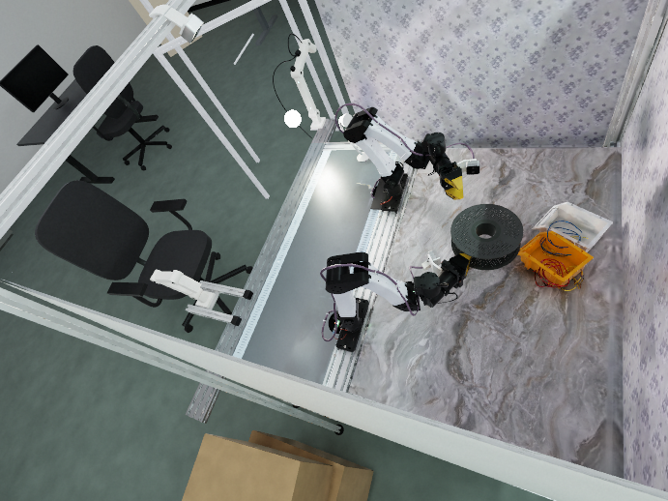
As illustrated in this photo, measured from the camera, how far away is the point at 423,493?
166.4 centimetres

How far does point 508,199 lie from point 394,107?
0.614 meters

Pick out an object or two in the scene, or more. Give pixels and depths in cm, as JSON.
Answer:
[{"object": "dark grey round spool", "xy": [481, 224], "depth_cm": 113.0}]

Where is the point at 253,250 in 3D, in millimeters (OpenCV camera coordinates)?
(-613, 2, 2793)

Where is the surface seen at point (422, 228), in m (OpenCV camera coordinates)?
(0.352, -0.087, 1.460)

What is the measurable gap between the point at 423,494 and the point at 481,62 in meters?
1.802

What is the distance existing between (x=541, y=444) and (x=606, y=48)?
118.5 centimetres

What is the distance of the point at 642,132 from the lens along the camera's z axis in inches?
44.03

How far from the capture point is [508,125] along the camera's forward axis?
4.901ft

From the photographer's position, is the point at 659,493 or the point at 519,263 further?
the point at 519,263

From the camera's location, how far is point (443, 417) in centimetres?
109.9

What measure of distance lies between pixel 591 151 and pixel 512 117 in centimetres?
30.5

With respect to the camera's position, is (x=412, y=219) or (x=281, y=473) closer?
(x=281, y=473)

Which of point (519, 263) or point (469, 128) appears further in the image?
point (469, 128)

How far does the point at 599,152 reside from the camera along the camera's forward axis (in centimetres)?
137.2

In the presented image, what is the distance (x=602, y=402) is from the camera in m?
0.993

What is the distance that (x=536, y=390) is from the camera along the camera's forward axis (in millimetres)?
1057

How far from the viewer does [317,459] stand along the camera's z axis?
1.462 metres
